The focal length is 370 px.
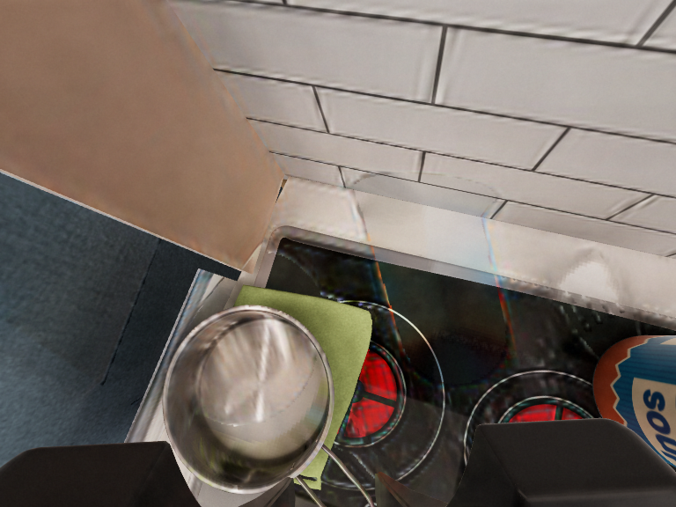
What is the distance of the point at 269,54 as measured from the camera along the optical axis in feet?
0.464

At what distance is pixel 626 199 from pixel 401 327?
133mm

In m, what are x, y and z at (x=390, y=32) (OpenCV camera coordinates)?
(0.016, -0.069, 0.114)

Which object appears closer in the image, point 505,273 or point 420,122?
point 420,122

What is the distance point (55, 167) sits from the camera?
0.106 m

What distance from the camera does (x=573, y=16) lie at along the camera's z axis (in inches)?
3.66

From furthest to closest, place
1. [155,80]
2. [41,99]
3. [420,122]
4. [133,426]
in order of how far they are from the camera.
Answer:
[133,426]
[420,122]
[155,80]
[41,99]

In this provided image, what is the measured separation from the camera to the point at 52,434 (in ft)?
1.008

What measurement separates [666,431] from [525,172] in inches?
4.87

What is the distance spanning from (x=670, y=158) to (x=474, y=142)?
0.225 ft

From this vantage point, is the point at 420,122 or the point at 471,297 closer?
the point at 420,122

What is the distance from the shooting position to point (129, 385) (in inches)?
15.20

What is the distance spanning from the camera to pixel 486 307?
0.740 ft

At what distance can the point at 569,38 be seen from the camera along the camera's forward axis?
0.099 metres

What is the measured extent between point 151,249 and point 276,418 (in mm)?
231

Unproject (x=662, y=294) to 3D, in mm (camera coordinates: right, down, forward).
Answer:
(191, 24, 215)

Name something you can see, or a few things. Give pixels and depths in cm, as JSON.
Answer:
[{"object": "silver metal pot", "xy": [228, 432], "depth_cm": 22.9}]

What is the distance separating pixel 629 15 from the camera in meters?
0.089
